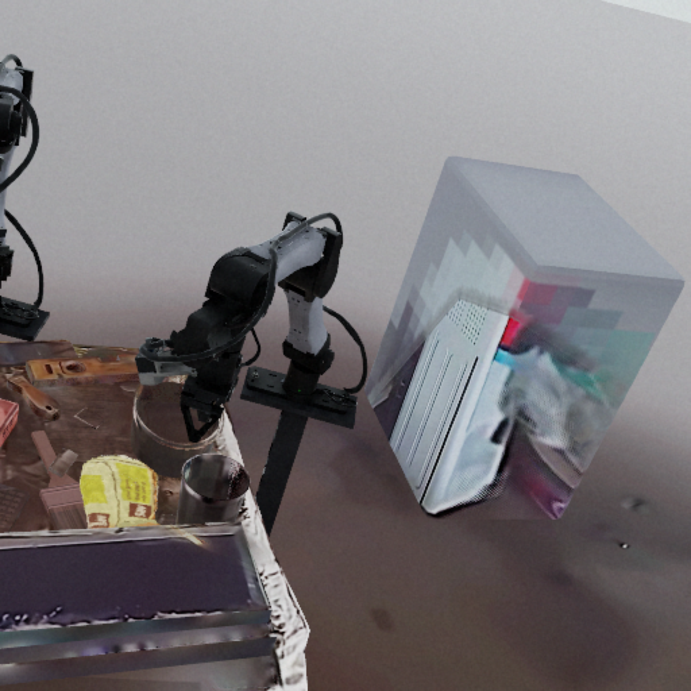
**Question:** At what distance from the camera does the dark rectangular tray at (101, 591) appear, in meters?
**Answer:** 1.29 m

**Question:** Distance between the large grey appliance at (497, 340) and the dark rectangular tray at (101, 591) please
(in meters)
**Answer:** 1.41 m

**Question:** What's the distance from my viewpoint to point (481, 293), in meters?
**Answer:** 2.55 m

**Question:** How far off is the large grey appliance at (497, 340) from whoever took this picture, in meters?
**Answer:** 2.47 m

